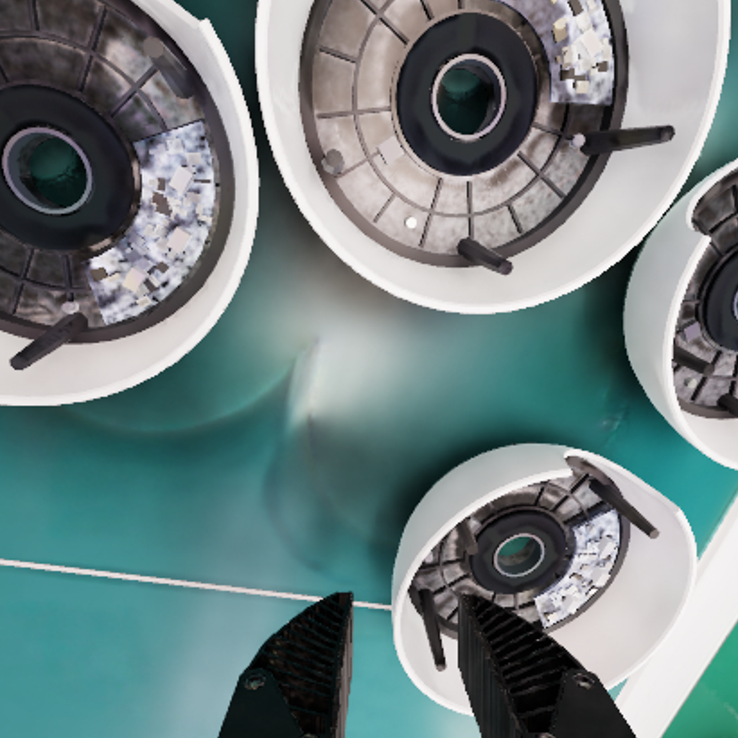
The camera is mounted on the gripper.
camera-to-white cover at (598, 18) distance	5 inches
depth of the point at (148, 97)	5 inches
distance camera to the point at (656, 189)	5 inches
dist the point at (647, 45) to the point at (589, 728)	7 inches
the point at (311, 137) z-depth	5 inches
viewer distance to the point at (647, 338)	6 inches
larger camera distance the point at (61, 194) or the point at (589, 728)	the point at (61, 194)
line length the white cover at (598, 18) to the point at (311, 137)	4 inches
